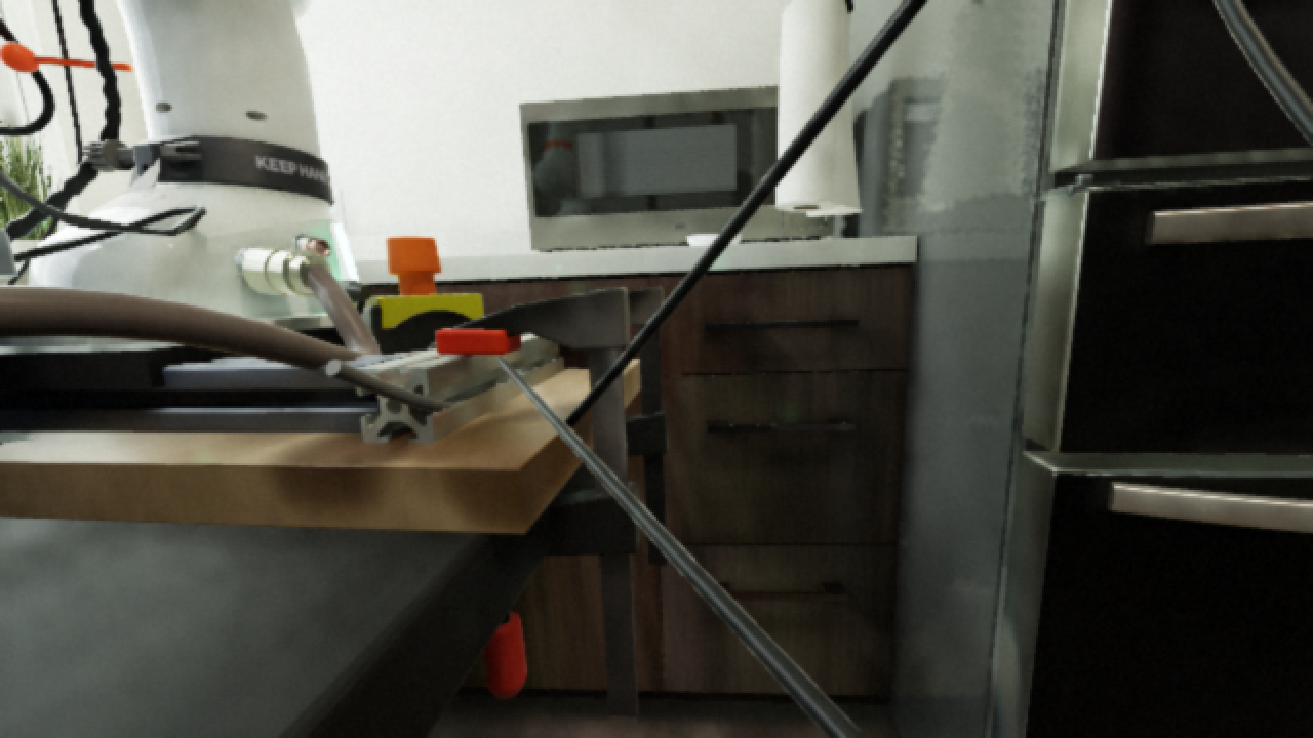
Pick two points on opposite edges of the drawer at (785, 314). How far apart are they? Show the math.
Actual span ≈ 15.0 cm
Edge pixels: (784, 272), (788, 371)
Span in the image = √((788 - 784)² + (371 - 272)²) = 99 px
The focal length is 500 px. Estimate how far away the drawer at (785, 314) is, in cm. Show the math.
Distance = focal length × actual span / span in the image = 500 × 15.0 / 99 = 75.8 cm
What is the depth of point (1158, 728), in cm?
48.9
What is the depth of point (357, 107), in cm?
133.0
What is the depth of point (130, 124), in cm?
133.5
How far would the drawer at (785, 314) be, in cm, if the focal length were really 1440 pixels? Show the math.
Distance = focal length × actual span / span in the image = 1440 × 15.0 / 99 = 218.2 cm
